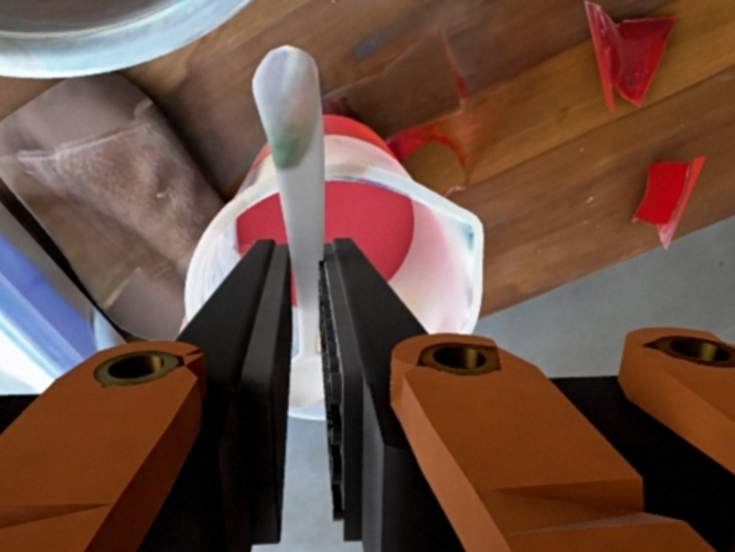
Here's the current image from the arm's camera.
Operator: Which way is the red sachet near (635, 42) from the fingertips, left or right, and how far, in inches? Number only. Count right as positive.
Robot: +6.9
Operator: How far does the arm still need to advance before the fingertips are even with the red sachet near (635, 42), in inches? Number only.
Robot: 7.2
